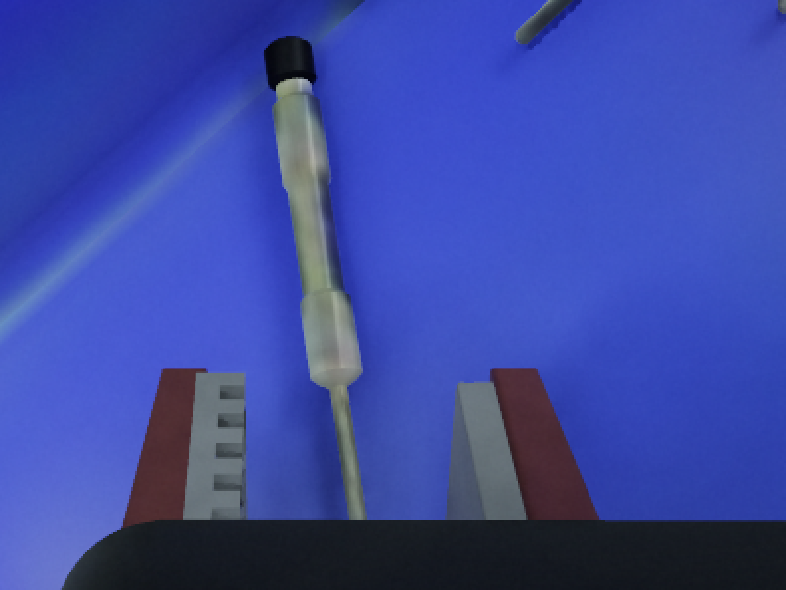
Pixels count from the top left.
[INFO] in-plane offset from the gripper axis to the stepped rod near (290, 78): left by 0.2 inches, up by 0.5 inches
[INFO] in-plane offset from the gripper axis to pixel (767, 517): right by 1.8 inches, down by 0.8 inches
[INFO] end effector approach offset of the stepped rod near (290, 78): 2.4 inches
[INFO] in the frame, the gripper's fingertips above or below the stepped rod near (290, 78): below
